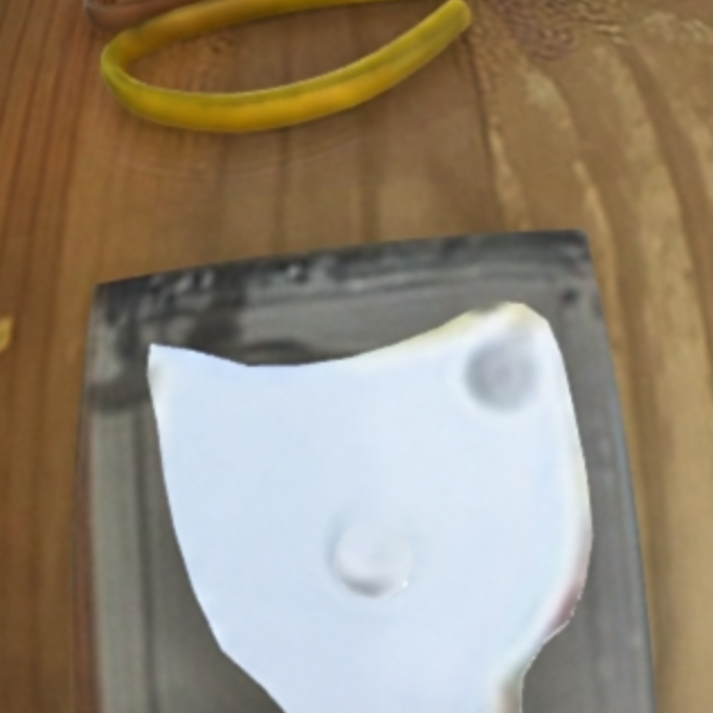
The distance from the camera to the spot at pixel [158, 338] comes out to 135 millimetres.
Comparing how far the spot at pixel [167, 554] and the spot at pixel [228, 408] are from the camera, the nearer is the spot at pixel [228, 408].
The spot at pixel [115, 10] is at a depth of 164 millimetres.
From where the picture was taken, the spot at pixel [376, 610] is about 80 millimetres away.
The distance from the camera to the spot at pixel [93, 374] is 133 millimetres.
The Euclidean distance from the spot at pixel [79, 626] to the spot at pixel [376, 610] measures 66 millimetres.
The estimated distance from the spot at pixel [115, 10] to the spot at pixel [167, 554] is 138 millimetres.
